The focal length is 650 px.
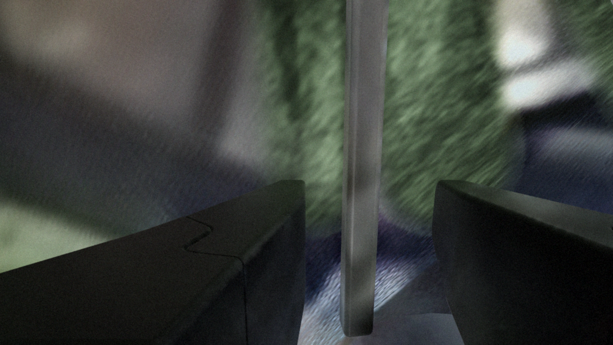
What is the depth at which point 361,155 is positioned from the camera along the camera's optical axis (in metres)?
0.112

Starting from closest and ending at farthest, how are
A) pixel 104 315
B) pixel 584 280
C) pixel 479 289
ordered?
pixel 104 315 < pixel 584 280 < pixel 479 289

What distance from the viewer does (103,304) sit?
1.56 inches

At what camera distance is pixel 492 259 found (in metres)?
0.079

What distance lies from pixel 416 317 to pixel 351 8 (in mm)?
67

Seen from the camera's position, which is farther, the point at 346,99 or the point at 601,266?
the point at 346,99

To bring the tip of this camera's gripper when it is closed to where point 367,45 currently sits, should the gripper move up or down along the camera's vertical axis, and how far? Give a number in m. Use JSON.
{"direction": "up", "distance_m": 0.025}

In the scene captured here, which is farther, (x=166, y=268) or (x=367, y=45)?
(x=367, y=45)

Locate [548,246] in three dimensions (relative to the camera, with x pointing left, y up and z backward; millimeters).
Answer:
(-24, -7, -65)

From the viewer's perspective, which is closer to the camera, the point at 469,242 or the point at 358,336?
the point at 469,242

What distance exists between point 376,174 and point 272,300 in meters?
0.051

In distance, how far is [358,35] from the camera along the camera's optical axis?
10.3 centimetres

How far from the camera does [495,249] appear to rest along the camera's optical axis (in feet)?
0.255

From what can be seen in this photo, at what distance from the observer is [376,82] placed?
106mm

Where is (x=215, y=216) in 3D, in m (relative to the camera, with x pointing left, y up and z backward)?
(0.010, -0.005, -0.070)

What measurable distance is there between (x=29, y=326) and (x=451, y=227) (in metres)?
0.068

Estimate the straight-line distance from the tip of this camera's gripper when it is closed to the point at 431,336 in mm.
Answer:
40

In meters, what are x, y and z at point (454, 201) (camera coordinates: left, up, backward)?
(-0.021, -0.004, -0.091)

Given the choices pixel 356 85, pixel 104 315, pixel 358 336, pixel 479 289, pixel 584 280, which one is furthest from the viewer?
pixel 358 336

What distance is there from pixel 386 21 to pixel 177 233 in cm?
5.7

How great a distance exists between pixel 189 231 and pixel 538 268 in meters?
0.036

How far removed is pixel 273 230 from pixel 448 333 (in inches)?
3.13

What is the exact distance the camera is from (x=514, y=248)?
0.072m

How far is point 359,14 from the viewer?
10.1 cm

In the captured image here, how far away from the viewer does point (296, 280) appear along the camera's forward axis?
85mm

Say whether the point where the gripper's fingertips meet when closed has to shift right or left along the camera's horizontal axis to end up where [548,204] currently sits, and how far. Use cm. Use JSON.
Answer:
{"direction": "right", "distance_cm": 1.9}

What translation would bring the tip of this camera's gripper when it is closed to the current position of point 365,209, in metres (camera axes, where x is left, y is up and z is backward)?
(0.000, -0.002, -0.010)
